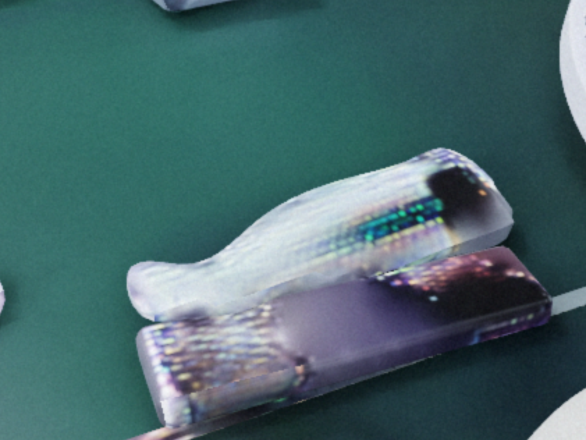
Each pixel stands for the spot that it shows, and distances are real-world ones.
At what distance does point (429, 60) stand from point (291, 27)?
0.07 m

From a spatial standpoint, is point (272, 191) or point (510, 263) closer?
point (510, 263)

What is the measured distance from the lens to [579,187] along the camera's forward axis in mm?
324

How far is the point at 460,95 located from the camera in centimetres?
37.5

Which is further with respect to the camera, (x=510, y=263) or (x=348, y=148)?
(x=348, y=148)

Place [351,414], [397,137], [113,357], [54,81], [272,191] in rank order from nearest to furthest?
[351,414] < [113,357] < [272,191] < [397,137] < [54,81]

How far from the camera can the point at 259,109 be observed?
37.4cm

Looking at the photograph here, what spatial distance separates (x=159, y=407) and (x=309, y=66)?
0.19 metres

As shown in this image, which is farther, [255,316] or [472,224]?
[472,224]

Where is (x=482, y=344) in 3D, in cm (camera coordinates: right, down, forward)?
(5.1, 3.4, 26.9)

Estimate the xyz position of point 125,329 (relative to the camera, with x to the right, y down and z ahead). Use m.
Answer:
(-0.046, 0.030, 0.281)

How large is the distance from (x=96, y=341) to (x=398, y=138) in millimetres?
134

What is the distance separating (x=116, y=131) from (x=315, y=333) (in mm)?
142

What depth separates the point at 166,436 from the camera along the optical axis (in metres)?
0.25

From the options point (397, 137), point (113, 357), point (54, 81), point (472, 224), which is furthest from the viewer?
point (54, 81)

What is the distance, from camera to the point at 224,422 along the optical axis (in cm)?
25.1

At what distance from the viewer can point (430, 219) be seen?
0.958ft

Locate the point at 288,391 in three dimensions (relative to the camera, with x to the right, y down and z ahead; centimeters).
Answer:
(-0.1, 4.3, 25.4)

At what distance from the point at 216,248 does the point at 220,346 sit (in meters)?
0.06

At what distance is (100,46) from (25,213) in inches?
4.57

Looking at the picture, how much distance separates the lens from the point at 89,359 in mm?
272

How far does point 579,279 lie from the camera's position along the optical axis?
28.8 cm

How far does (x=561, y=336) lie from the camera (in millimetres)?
269
